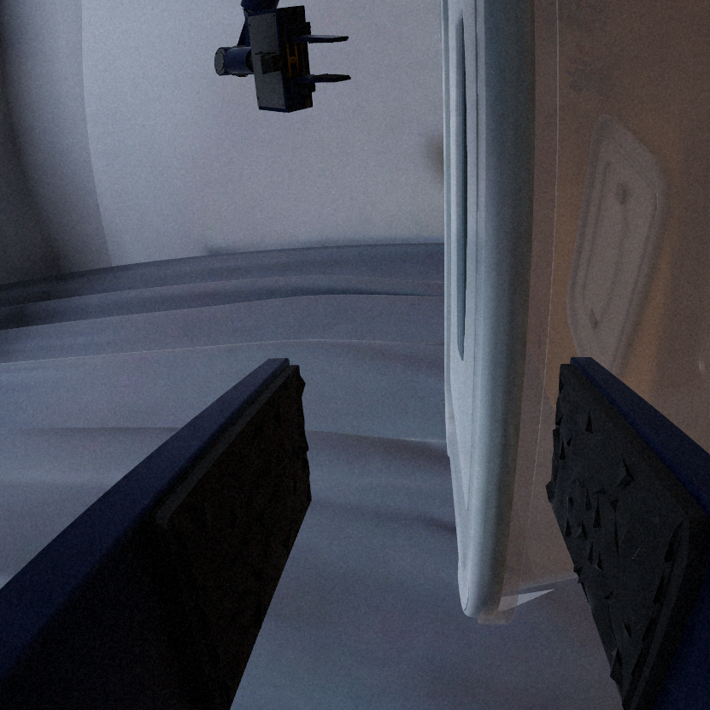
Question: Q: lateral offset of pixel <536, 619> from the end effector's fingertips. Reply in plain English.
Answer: It comes to 98mm to the right.

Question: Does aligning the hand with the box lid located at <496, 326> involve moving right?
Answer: Yes

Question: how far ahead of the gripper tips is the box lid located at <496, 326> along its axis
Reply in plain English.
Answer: Looks like 43mm.

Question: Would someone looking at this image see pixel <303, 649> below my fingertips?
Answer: Yes.

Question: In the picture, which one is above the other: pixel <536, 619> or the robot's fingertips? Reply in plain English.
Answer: The robot's fingertips appear above pixel <536, 619> in the picture.

